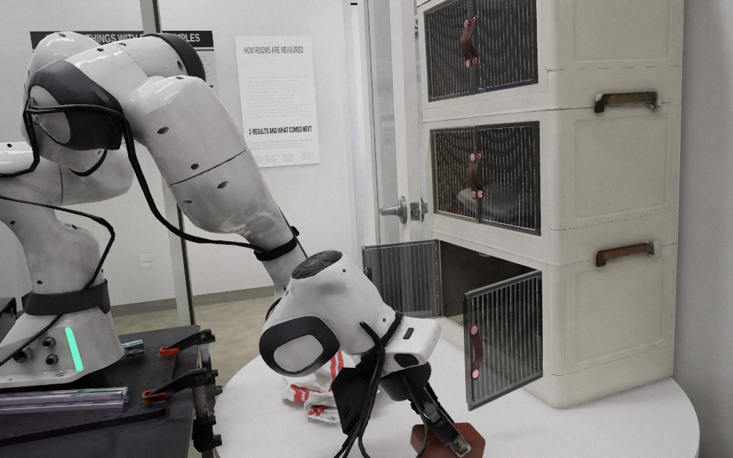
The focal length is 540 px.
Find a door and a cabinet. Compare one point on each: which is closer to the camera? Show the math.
Door: pixel (401, 211), depth ≈ 174.9 cm
Cabinet: pixel (540, 207), depth ≈ 94.3 cm
Comparison: 94.3 < 174.9
Answer: cabinet
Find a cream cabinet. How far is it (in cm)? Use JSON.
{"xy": [532, 334], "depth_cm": 97.1}
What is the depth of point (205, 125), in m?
0.608
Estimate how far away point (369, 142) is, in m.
2.436
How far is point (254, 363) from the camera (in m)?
1.258
